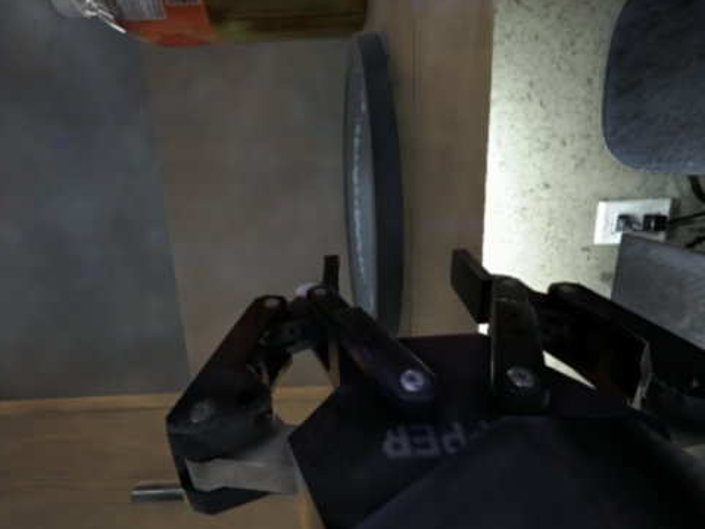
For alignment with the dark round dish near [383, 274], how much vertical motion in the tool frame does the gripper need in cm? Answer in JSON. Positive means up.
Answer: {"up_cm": -0.9}
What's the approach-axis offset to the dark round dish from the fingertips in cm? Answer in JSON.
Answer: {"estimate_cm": 0.6}
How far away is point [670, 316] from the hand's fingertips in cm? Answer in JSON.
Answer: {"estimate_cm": 44.8}
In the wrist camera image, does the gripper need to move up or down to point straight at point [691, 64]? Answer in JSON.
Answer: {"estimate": "up"}
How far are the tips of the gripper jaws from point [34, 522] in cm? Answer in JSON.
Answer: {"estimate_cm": 36.4}
